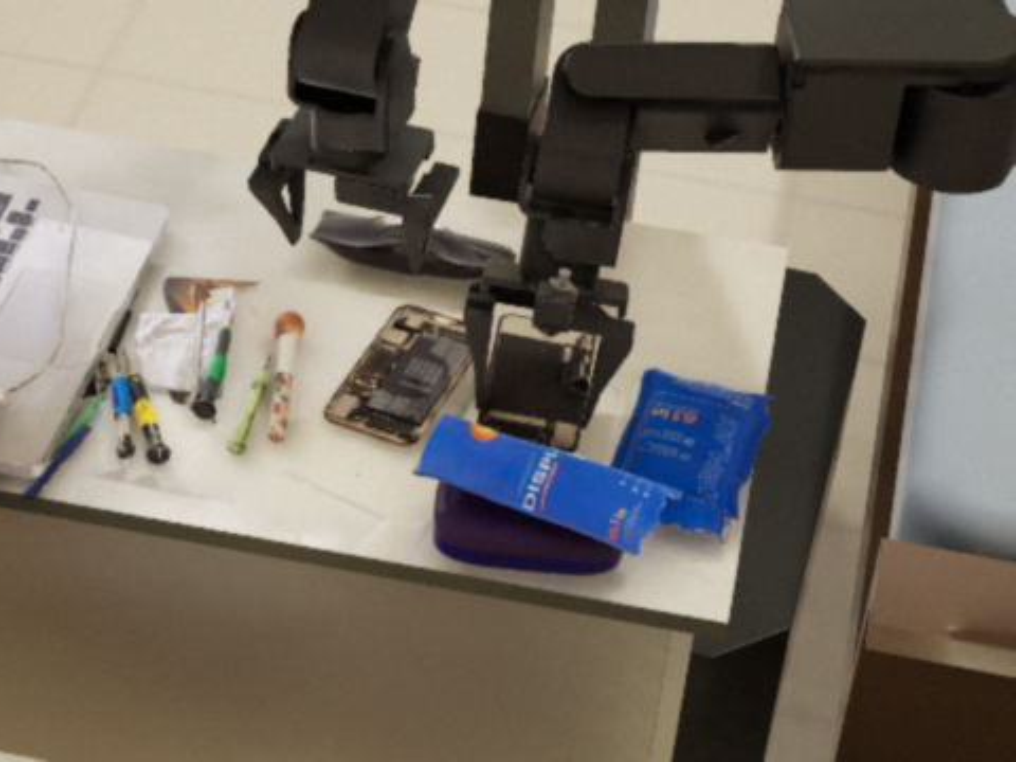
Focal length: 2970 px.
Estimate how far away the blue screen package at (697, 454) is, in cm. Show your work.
True size ≈ 9.7 cm
Endpoints: (624, 430), (750, 472)
Size in the image = √((750 - 624)² + (472 - 430)²) = 133 px
Distance = focal length · true size / size in the image = 2970 · 9.7 / 133 = 216.6 cm
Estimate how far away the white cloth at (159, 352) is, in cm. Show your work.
True size ≈ 4.3 cm
Endpoints: (135, 352), (194, 352)
Size in the image = 194 - 135 = 59 px
Distance = focal length · true size / size in the image = 2970 · 4.3 / 59 = 216.5 cm
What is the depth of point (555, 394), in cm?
212.6
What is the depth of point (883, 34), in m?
2.04
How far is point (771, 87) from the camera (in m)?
2.04
